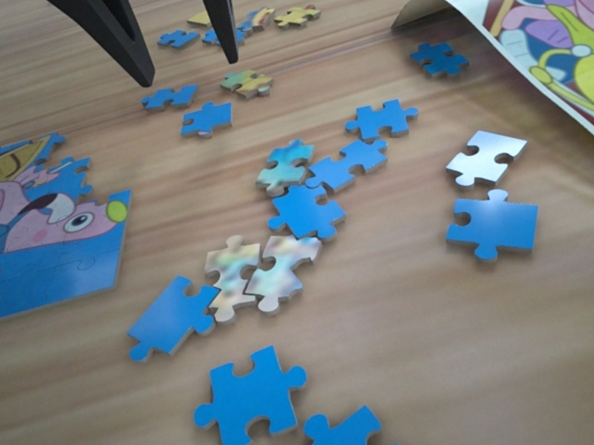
how far away is the spot at (251,132) from the camera in this shot
[A] 9.2 cm
[B] 18.7 cm
Answer: B
how far away is the spot at (167,59) from the camera in this shot
[A] 37.8 cm
[B] 26.1 cm
Answer: B
how far away is the spot at (338,79) from the camera in this shot
[A] 37.7 cm
[B] 20.1 cm
Answer: B
how far away is the spot at (227,176) from the camera in this shot
[A] 30.8 cm
[B] 17.0 cm
Answer: B
how far away is the spot at (44,154) from the camera in this shot
[A] 36.3 cm
[B] 20.9 cm
Answer: B
how far away is the spot at (337,353) from the camera in this shot
[A] 34.3 cm
[B] 15.9 cm
[C] 23.4 cm
[D] 10.8 cm
Answer: D
